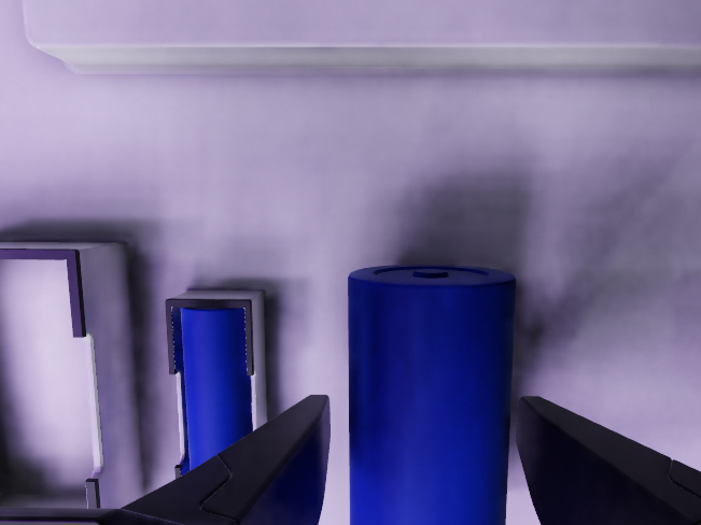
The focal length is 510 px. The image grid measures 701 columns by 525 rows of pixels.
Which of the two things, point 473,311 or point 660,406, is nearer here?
point 473,311

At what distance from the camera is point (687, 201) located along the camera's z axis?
4.41 inches

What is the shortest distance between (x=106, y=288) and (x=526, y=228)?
94 millimetres

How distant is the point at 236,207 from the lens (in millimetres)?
118

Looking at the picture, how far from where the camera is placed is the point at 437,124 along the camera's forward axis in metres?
0.114

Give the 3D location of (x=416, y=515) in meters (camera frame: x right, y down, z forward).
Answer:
(0.012, 0.046, 0.089)

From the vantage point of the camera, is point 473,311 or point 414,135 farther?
point 414,135

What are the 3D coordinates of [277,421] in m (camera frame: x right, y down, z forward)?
(-0.013, 0.028, 0.087)

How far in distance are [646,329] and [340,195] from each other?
0.078 meters

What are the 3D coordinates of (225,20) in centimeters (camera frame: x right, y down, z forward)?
(-2.4, -4.6, 10.1)

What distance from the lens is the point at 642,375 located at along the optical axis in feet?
0.382

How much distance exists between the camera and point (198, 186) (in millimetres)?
118

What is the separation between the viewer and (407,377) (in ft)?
0.285

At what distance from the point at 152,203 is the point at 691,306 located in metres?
0.127

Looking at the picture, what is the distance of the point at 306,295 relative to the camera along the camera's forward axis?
4.69 inches

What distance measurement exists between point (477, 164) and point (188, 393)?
0.081 metres

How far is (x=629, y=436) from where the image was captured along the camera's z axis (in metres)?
0.118

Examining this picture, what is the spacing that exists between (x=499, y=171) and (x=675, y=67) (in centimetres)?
4.3

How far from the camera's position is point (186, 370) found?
0.110 m

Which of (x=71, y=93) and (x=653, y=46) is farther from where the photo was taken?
(x=71, y=93)

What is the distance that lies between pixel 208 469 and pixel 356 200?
0.221 ft
